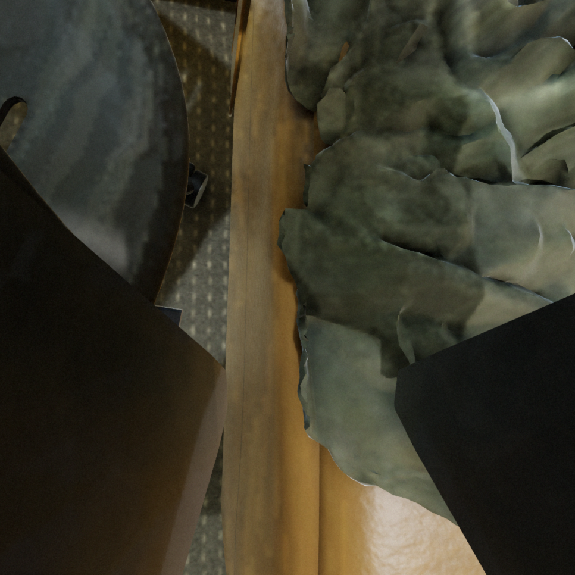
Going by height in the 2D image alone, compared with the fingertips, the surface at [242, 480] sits lower.
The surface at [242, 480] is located 0.188 meters from the end effector's fingertips.
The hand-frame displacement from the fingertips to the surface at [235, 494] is 0.043 meters to the left, 0.192 meters down and 0.126 meters forward.
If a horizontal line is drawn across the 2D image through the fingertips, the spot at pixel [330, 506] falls below it.
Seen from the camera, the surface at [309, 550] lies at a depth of 0.124 meters.
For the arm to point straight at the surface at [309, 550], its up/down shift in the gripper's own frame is 0.081 meters down.
